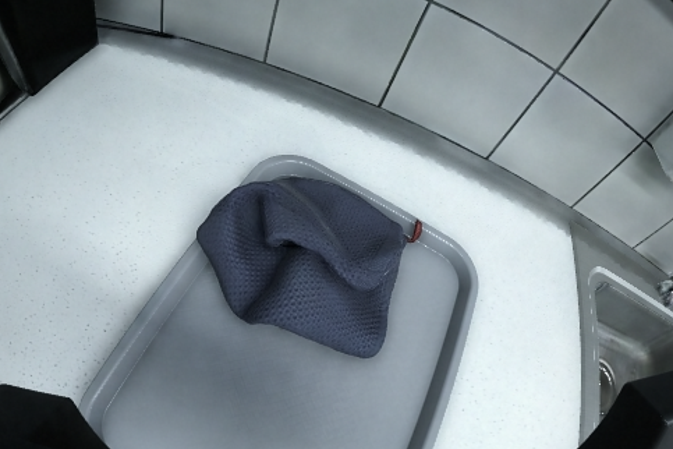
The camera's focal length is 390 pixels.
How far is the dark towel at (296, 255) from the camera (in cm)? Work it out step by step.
Actual span ≈ 21.0 cm
Edge pixels: (202, 223), (393, 288)
Span in pixels = sqrt((393 - 202)^2 + (288 - 223)^2) = 202 px
Distance = focal length * actual span / span in pixels = 390 * 21.0 / 202 = 40.5 cm
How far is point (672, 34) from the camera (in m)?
0.308
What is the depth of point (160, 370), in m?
0.318
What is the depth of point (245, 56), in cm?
57.2
